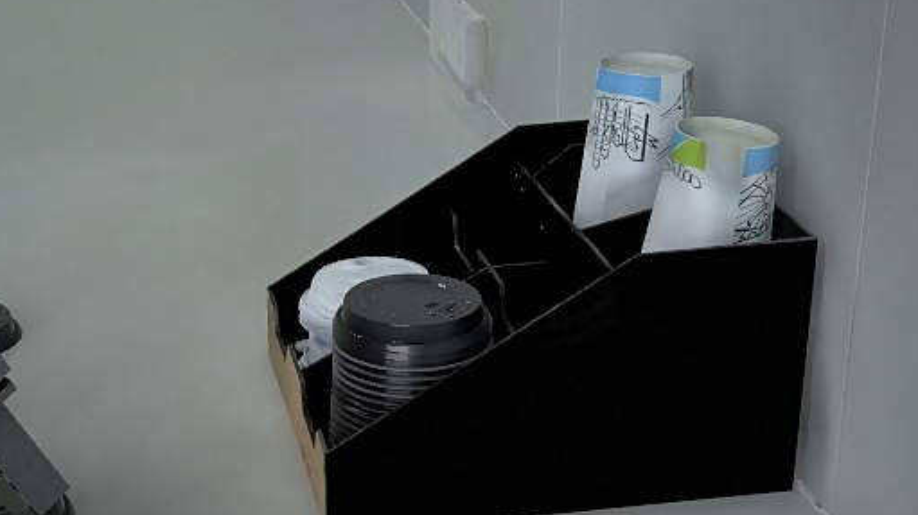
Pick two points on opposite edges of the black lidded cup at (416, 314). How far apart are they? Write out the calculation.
True size ≈ 8.7 cm
Edges: (336, 314), (490, 314)
Size in the image = 490 - 336 = 154 px
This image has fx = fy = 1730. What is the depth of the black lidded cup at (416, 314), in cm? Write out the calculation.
Depth = focal length * true size / size in the image = 1730 * 8.7 / 154 = 97.7 cm
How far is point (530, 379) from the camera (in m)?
0.948
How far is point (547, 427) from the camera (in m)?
0.962
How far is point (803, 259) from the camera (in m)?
0.945
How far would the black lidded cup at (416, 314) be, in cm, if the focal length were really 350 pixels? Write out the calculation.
Depth = focal length * true size / size in the image = 350 * 8.7 / 154 = 19.8 cm
